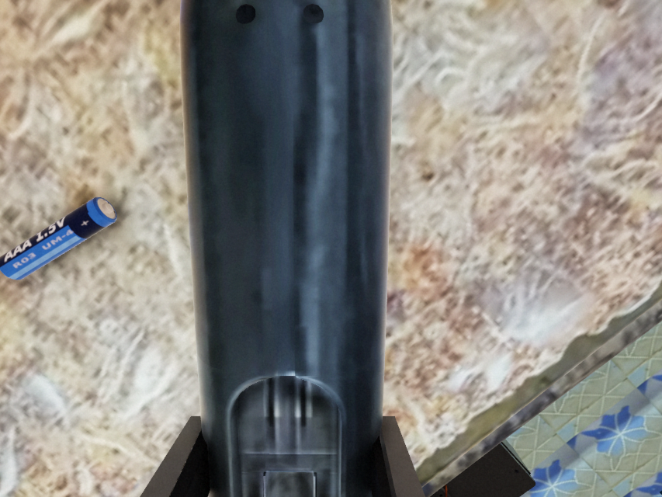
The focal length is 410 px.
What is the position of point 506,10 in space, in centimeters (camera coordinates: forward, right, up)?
(13.4, 5.7, 7.8)

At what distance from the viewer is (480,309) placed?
155 mm

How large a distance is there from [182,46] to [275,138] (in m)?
0.03

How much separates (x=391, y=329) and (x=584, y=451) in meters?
1.58

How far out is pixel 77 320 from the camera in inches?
6.01

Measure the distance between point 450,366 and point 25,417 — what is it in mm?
169

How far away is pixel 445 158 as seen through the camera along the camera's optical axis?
0.470 feet

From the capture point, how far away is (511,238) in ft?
0.49

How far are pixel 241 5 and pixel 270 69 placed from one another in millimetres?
12

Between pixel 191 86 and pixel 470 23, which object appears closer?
pixel 191 86

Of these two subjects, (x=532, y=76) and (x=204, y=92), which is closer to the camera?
(x=204, y=92)

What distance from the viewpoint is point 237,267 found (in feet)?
0.26

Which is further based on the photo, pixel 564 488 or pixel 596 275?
pixel 564 488

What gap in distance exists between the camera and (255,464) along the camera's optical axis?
0.10 meters

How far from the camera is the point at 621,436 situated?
52.81 inches

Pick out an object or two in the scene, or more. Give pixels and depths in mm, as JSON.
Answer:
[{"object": "blue battery", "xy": [50, 245], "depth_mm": 136}]

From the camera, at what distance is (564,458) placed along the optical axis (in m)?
1.36

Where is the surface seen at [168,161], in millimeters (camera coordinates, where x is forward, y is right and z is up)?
(142, -57, 30)
